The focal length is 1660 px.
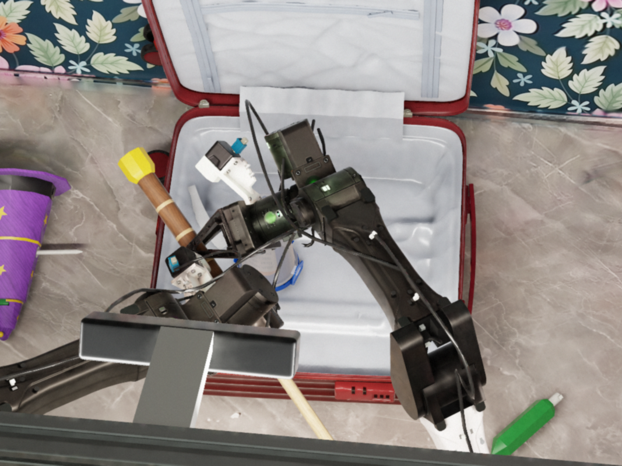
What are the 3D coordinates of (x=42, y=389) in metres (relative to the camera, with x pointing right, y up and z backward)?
(-0.283, -0.165, -1.758)

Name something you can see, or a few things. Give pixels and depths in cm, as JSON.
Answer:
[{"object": "brown rod", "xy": [168, 212], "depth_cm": 210.2}, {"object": "purple cone", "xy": [17, 196], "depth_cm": 227.1}, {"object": "crystal", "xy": [505, 437], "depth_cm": 217.1}]

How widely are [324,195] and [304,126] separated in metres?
0.10

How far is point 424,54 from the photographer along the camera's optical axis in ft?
7.20

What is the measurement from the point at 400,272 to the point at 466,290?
453 mm

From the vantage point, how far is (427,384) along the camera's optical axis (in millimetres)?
1857

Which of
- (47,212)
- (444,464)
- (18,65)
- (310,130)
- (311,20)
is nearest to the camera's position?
(444,464)

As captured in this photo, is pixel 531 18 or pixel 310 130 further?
pixel 531 18

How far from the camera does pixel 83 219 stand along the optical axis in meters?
2.39

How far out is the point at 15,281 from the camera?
2272 mm

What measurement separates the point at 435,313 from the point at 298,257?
20.11 inches

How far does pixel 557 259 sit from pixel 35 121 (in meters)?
0.80

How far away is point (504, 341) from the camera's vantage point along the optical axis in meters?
2.28

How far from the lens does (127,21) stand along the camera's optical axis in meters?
2.42

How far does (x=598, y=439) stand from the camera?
2198mm

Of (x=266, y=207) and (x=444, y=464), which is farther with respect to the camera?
(x=266, y=207)

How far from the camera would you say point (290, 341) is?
1237 mm

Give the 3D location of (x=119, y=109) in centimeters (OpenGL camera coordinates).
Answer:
(-28.6, 18.5, -249.3)
